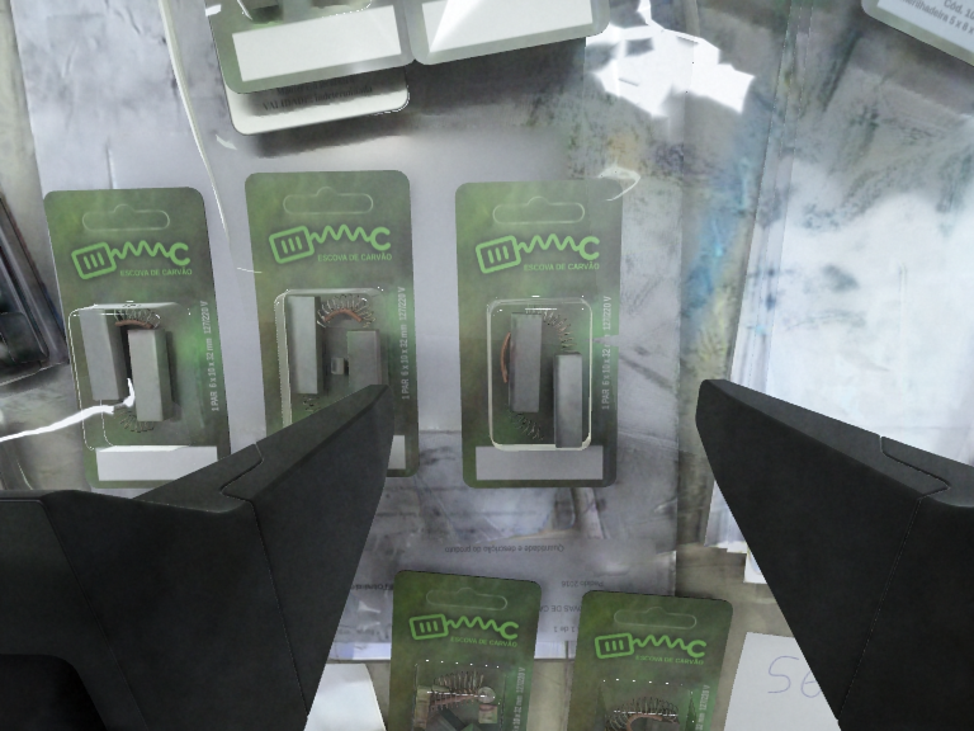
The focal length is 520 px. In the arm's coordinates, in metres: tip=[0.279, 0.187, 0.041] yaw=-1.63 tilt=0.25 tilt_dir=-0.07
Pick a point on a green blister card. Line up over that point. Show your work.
Green blister card: pixel (143, 358)
Spot straight below the gripper: (529, 360)
Offset right in the image ≈ -0.126 m
Offset up in the image ≈ 0.004 m
Image right, in the arm's axes = (cos(yaw), sin(yaw)) = (cos(-1.63), sin(-1.63)) = (-0.059, -0.998)
Image up, in the arm's axes = (-sin(yaw), cos(yaw)) = (0.998, -0.059)
Move = offset right * image right + offset up * image up = -0.126 * (-0.059, -0.998) + 0.004 * (0.998, -0.059) = (0.011, 0.126) m
New position = tip + move = (0.279, 0.187) + (0.011, 0.126) = (0.290, 0.313) m
Distance to move = sqrt(0.011^2 + 0.126^2) = 0.126 m
Lined up before moving (within 0.02 m)? 0.126 >= 0.02, so no
